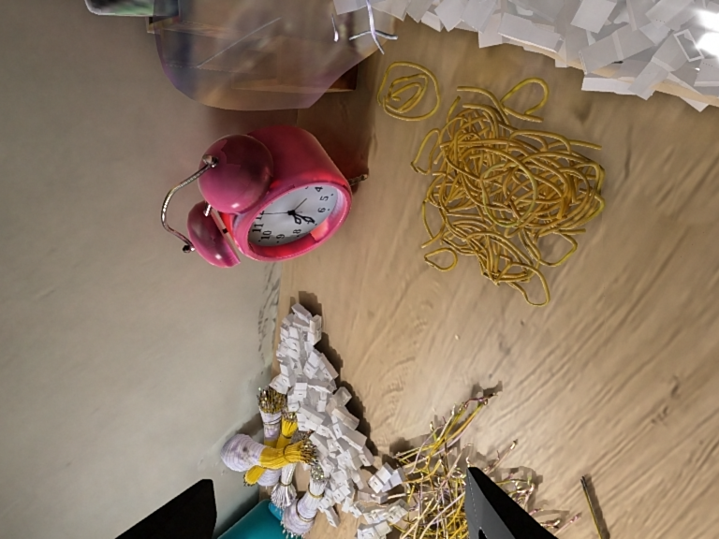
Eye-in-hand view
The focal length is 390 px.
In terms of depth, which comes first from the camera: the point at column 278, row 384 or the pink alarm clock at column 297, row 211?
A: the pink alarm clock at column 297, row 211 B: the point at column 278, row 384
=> A
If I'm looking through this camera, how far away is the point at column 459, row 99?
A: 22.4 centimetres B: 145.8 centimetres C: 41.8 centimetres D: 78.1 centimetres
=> A
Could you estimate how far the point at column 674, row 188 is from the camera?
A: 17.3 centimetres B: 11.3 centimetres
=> A
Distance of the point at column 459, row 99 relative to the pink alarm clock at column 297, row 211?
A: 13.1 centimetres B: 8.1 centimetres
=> A
